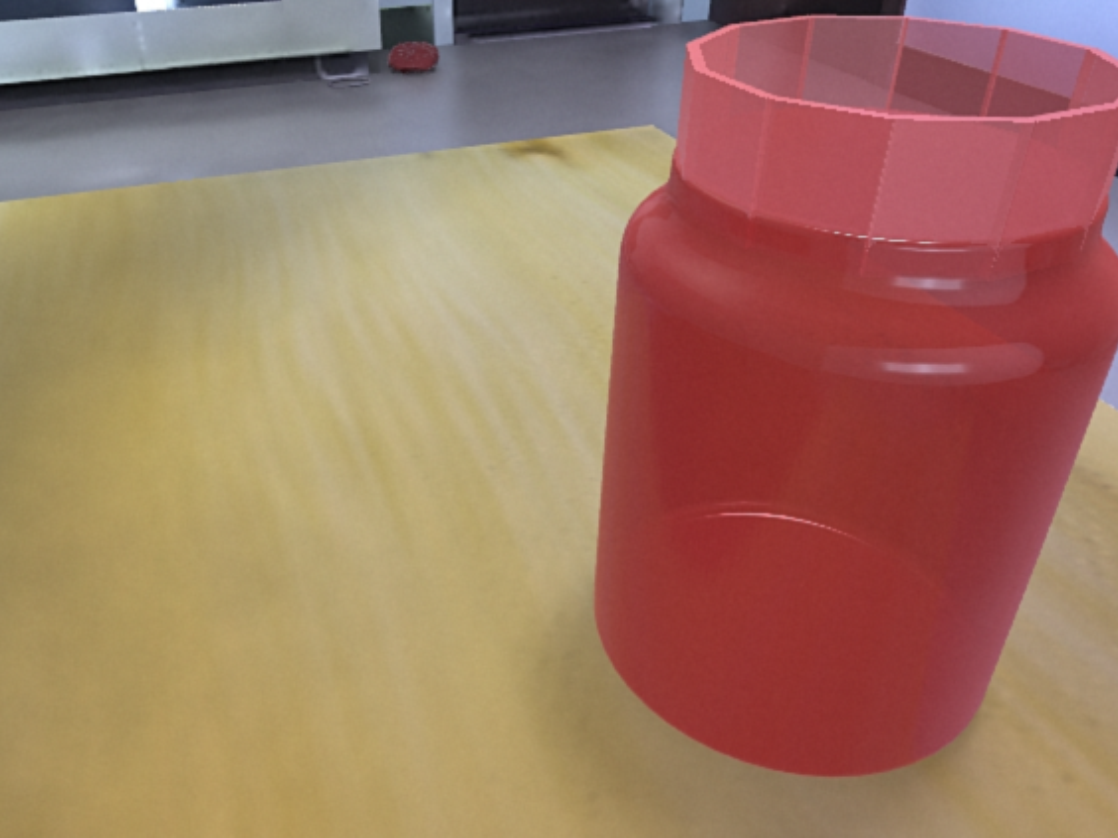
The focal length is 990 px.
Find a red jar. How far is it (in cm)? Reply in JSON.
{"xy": [962, 323], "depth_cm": 9.7}
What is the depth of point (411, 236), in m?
0.286
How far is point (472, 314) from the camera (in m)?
0.245
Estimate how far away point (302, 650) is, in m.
0.152
